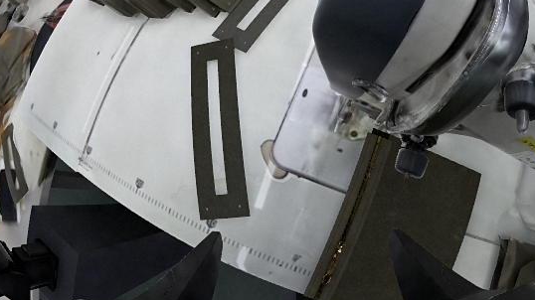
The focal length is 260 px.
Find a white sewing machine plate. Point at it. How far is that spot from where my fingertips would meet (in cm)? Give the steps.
Where the fingertips would meet: pixel (307, 241), depth: about 12.1 cm
White sewing machine plate: pixel (323, 104), depth: about 27.4 cm
Ahead = object depth - fingertip depth = 27.4 - 12.1 = 15.3 cm
Right of the fingertips: about 2.7 cm
Down from the fingertips: about -8.5 cm
Straight-line distance = sqrt(ahead^2 + right^2 + down^2) = sqrt(15.3^2 + 2.7^2 + (-8.5)^2) = 17.7 cm
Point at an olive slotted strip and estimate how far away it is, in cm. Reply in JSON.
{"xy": [212, 210], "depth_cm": 25.4}
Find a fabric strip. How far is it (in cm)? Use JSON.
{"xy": [7, 136], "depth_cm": 32.6}
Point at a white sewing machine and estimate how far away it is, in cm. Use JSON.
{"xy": [512, 86], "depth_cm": 6.0}
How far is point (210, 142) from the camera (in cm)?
26.8
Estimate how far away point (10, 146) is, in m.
0.321
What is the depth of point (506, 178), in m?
0.251
